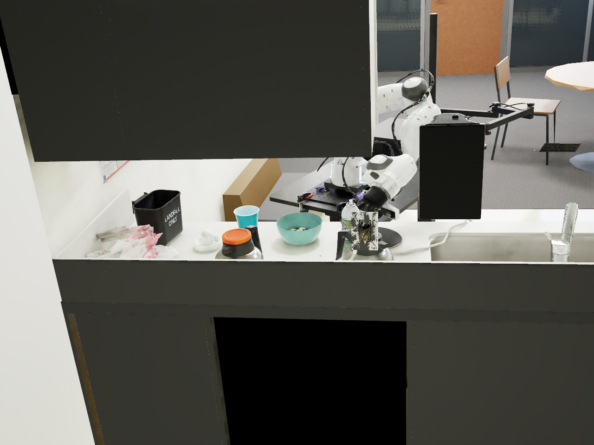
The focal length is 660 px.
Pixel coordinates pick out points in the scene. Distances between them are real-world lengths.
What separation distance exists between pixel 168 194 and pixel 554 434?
1585 millimetres

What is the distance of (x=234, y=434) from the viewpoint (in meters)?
2.30

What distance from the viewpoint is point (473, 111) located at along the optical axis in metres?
2.79

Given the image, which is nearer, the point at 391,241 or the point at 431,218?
the point at 431,218

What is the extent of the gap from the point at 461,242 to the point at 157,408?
4.040 ft

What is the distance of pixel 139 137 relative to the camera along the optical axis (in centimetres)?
184.8

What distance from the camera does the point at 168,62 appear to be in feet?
5.73

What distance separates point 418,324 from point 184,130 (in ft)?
2.92

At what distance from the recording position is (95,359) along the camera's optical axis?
2201 mm

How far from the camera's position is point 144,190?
9.279 feet

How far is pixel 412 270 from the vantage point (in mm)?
1899

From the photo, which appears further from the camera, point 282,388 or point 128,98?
point 282,388

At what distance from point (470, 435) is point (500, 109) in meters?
1.33

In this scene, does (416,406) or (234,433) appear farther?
(234,433)

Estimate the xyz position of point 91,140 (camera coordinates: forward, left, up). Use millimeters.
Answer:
(1873, 584, 233)

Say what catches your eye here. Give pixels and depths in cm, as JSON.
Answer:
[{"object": "faucet", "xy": [571, 214], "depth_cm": 203.9}, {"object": "white juicer", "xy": [209, 240], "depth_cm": 240.1}, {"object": "teal bowl", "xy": [300, 239], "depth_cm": 236.4}]

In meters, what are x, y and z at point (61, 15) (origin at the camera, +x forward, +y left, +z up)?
(1.737, 0.623, 0.547)

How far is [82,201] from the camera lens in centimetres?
227.1
